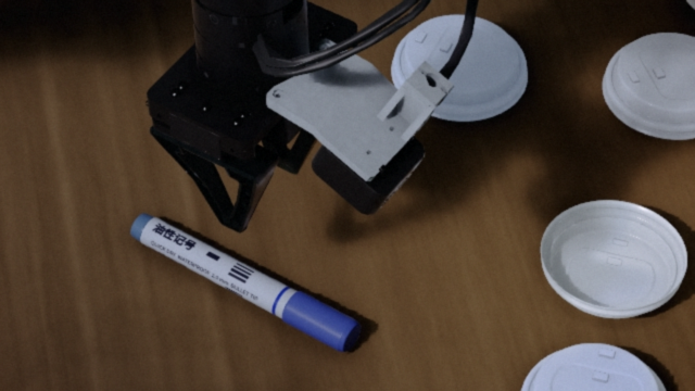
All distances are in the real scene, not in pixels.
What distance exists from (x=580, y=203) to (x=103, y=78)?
29.4cm

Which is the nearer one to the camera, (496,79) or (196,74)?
(196,74)

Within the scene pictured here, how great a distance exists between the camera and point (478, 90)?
1.654 m

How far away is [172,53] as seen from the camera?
1692 millimetres

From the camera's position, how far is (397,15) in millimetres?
1342

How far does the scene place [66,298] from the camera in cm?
155.6

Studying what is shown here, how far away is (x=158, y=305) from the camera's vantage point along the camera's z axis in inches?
61.20

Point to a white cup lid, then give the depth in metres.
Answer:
[640,257], 1.590 metres

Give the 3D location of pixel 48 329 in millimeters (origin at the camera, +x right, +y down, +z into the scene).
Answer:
(-163, 73, 1540)

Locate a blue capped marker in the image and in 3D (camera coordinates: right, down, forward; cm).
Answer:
(173, 240), at (-9.7, 2.5, 156.7)

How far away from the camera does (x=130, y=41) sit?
1698mm

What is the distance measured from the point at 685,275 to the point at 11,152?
393 mm

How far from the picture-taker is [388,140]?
1398mm

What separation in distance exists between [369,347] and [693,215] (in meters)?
0.213

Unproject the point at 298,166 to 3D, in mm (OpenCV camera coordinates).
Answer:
(-26, -15, 1510)

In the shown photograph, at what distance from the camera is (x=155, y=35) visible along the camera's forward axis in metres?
1.703

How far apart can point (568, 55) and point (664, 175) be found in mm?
110
